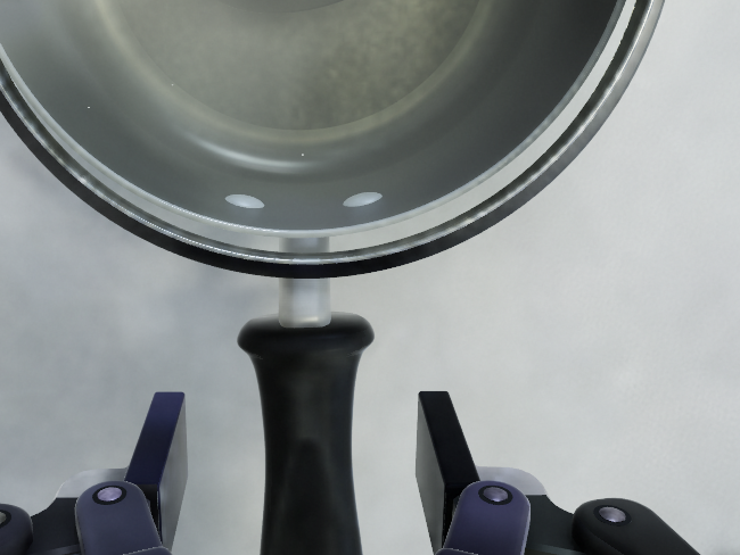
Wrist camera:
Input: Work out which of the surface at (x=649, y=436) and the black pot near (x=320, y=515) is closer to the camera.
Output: The black pot near (x=320, y=515)
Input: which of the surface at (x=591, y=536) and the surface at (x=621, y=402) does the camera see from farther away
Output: The surface at (x=621, y=402)
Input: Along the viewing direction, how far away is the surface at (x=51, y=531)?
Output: About 13.8 cm
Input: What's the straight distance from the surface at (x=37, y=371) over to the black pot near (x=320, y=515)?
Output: About 14.3 cm
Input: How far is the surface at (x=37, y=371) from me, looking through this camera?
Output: About 29.6 cm
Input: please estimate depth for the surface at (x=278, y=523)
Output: About 20.9 cm
